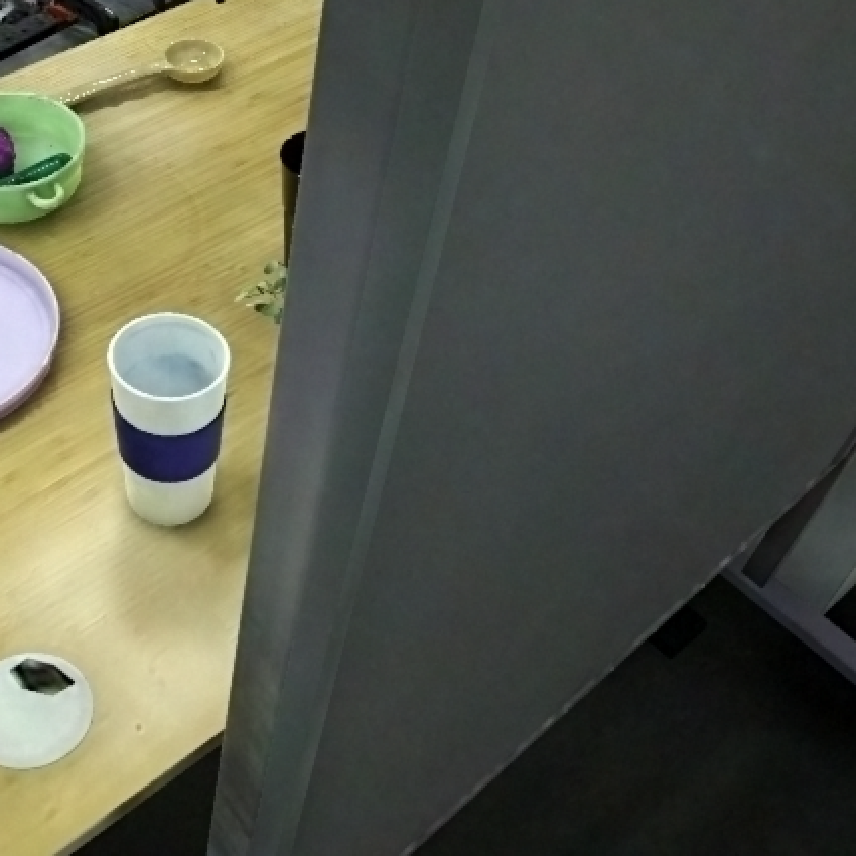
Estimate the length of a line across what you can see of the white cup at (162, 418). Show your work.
Physical size: about 8.0 cm
Edges: (114, 418), (223, 418)
Apparent size = 223 - 114 = 109 px
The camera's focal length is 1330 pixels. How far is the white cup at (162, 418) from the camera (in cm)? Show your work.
Distance from the camera = focal length * physical size / apparent size = 1330 * 8.0 / 109 = 97.6 cm
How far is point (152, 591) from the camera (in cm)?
101.8
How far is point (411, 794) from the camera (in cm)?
116.8
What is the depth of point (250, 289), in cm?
98.7
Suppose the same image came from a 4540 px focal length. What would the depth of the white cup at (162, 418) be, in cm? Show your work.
Distance from the camera = focal length * physical size / apparent size = 4540 * 8.0 / 109 = 333.2 cm
